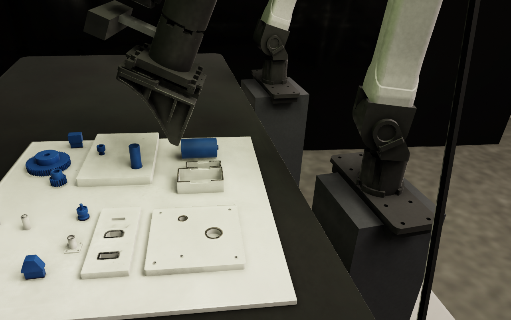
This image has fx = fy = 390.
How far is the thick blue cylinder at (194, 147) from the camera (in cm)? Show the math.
True size ≈ 6.2 cm
Edges: (181, 148), (218, 147)
Apparent size = sqrt((218 - 181)^2 + (148 - 147)^2) = 37 px
Depth = focal length * true size / apparent size = 390 * 6.2 / 37 = 65.4 cm
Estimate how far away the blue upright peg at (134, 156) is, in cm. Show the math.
True size ≈ 3.9 cm
Edges: (133, 143), (136, 169)
Apparent size = sqrt((136 - 133)^2 + (169 - 143)^2) = 26 px
Depth = focal length * true size / apparent size = 390 * 3.9 / 26 = 58.5 cm
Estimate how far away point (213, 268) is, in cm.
43.1
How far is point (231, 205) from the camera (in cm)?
52.8
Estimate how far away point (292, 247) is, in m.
0.483
